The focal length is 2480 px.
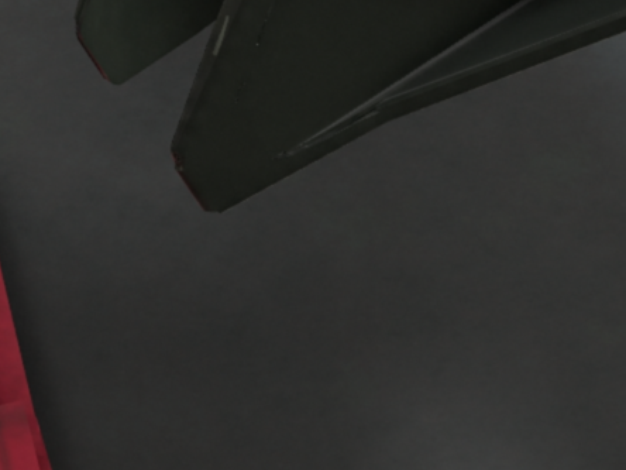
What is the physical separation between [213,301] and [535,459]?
0.082 metres

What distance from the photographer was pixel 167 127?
1.966 ft

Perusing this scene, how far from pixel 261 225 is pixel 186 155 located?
0.805ft

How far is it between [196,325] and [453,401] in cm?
5.9

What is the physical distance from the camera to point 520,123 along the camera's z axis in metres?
0.608

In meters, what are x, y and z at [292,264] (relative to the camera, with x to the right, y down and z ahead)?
(-0.005, 0.007, 0.563)

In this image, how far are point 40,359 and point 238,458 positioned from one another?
5.1cm

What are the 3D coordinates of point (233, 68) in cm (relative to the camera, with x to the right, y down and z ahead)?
(-1.0, -2.2, 32.1)

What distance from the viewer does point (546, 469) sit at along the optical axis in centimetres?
51.6

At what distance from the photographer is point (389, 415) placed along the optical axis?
52.6 centimetres

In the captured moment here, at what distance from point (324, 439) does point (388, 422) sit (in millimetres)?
15

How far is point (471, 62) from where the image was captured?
0.330m

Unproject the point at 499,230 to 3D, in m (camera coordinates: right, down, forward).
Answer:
(0.043, -0.001, 0.576)

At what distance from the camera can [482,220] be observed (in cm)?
57.8

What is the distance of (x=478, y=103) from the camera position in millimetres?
614

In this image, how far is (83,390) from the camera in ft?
1.730

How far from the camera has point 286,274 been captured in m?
0.560
